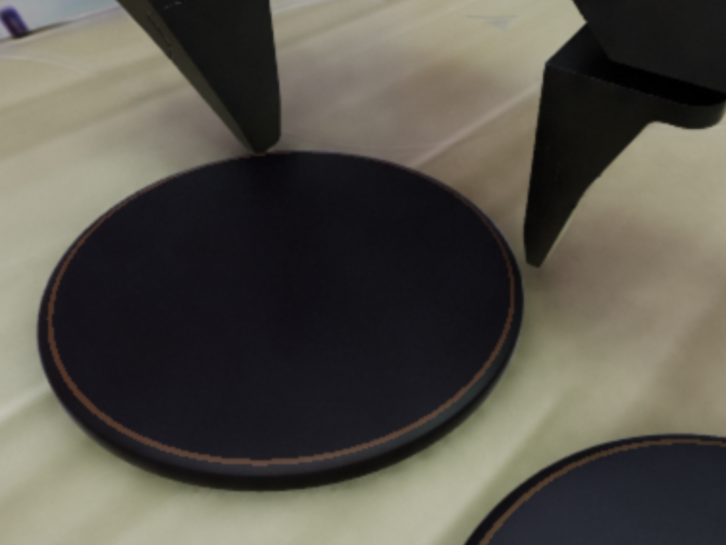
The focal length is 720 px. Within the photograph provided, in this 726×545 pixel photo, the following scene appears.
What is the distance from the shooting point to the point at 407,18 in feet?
0.994

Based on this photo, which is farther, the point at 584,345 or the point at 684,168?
the point at 684,168

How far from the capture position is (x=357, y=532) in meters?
0.132

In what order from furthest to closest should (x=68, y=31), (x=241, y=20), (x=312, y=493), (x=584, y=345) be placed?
(x=68, y=31) → (x=241, y=20) → (x=584, y=345) → (x=312, y=493)

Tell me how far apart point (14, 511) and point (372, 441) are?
0.210 ft

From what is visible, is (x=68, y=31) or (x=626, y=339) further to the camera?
(x=68, y=31)

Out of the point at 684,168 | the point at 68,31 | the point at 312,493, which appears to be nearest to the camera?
the point at 312,493

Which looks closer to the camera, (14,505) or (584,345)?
(14,505)

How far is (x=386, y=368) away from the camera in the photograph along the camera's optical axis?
151 millimetres

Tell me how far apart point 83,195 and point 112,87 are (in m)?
0.062

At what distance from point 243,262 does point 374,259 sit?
0.031m

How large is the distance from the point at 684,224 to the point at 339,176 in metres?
0.100

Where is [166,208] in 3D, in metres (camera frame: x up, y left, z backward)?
(0.016, 0.049, -0.193)

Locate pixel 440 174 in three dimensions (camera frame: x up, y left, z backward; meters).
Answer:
(0.030, -0.024, -0.216)

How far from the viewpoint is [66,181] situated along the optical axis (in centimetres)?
21.3

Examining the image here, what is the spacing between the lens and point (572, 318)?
0.170 metres

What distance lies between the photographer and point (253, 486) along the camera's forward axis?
13.6 cm

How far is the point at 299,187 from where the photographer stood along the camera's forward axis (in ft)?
0.655

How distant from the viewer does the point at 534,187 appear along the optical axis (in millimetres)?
146

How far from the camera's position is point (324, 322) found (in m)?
0.161

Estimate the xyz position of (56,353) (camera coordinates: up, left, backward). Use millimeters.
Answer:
(-16, 61, -156)

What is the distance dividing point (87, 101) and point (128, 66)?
2.6cm

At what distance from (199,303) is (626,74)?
0.340 feet
